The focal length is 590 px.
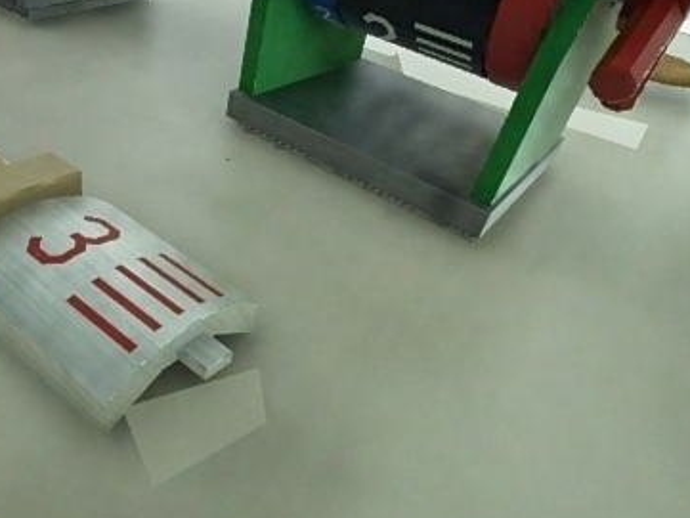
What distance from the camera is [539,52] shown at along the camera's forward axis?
19.6 cm

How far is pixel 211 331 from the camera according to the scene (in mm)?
136

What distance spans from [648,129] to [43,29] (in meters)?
0.35

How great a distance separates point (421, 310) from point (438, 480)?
0.06m

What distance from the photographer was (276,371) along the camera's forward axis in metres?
0.15

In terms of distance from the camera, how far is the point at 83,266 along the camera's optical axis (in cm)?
13.2

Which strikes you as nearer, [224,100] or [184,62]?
[224,100]

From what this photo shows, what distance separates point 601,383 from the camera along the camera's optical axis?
180mm

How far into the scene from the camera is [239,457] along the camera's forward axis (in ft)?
0.41

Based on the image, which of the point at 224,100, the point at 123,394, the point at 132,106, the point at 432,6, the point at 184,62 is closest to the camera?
the point at 123,394

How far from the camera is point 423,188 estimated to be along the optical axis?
0.23m

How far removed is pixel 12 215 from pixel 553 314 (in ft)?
0.54

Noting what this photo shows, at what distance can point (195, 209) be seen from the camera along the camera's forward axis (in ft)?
0.65

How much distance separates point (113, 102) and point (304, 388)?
171 millimetres

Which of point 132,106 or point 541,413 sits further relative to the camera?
point 132,106

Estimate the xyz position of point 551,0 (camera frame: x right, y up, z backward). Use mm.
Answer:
(59, 76, -192)

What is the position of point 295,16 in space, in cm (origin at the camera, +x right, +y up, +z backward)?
(-2.2, 10.1, -25.3)
